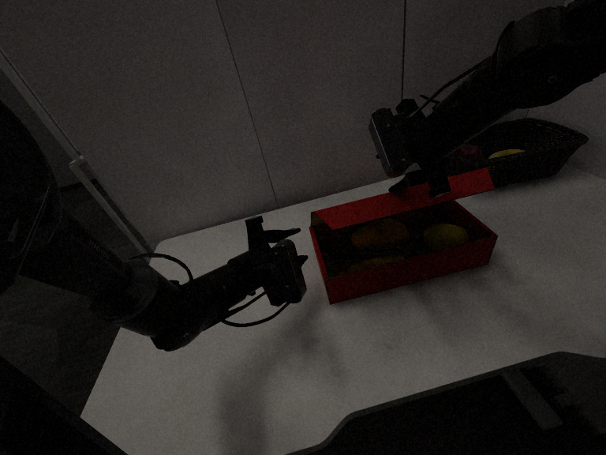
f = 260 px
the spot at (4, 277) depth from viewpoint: 8.8 cm
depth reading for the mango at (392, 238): 55.5 cm
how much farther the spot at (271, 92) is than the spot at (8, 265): 55.4 cm
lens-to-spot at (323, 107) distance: 68.0 cm
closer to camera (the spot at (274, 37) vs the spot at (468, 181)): the spot at (468, 181)
